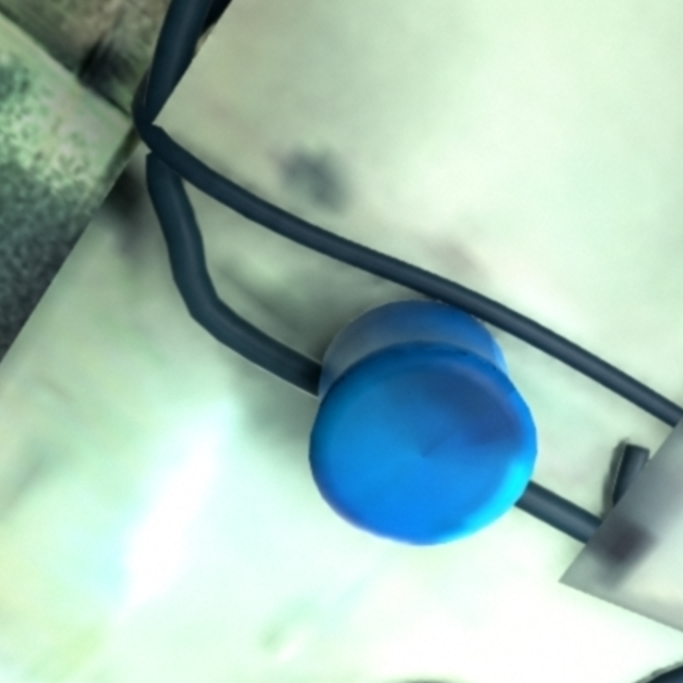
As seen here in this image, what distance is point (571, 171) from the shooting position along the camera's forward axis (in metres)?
0.188

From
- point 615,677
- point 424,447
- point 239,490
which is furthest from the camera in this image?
point 615,677

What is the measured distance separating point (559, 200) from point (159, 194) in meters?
0.096

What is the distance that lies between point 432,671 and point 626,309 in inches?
5.33

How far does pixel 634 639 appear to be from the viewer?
24.5 cm

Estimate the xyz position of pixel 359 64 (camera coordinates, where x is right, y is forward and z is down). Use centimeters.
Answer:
(0.4, 18.0, -6.2)

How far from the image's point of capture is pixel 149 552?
0.235 m

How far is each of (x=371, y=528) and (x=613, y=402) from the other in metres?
0.077

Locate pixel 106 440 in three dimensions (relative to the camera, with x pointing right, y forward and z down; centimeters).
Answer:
(-6.7, 22.0, 2.9)

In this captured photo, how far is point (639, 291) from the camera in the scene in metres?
0.199

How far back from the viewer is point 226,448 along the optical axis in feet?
0.722

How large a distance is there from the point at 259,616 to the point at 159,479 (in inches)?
2.32

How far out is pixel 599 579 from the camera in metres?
0.221

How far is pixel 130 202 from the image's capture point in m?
0.193

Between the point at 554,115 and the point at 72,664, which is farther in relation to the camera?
the point at 72,664

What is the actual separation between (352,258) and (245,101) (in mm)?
44

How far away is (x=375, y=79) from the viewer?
0.181 meters

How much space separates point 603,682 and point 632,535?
0.070m

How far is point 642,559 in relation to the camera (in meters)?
0.218

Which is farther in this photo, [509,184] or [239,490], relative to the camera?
[239,490]

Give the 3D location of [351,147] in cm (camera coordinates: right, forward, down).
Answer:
(0.2, 18.7, -4.5)

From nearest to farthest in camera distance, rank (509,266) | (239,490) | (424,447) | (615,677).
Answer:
(424,447) → (509,266) → (239,490) → (615,677)

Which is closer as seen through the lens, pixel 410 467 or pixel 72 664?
pixel 410 467
